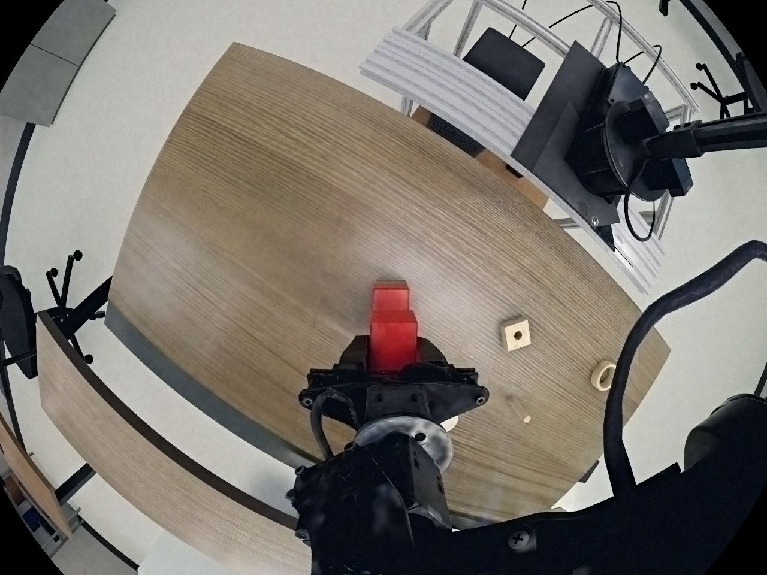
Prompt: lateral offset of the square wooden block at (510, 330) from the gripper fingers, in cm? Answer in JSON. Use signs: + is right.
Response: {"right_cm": 12.9}

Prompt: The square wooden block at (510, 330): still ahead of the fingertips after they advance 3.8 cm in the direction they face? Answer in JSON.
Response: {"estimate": true}

